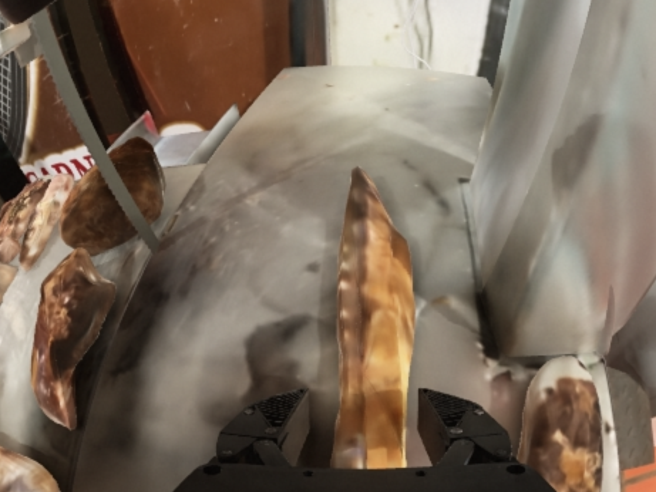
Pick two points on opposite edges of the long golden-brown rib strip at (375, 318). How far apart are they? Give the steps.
True size ≈ 5.5 cm
Edges: (337, 317), (415, 320)
Apparent size = √((415 − 337)² + (320 − 317)²) = 78 px
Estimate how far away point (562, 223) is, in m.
0.13
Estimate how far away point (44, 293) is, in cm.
19.7
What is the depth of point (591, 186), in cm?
11.5
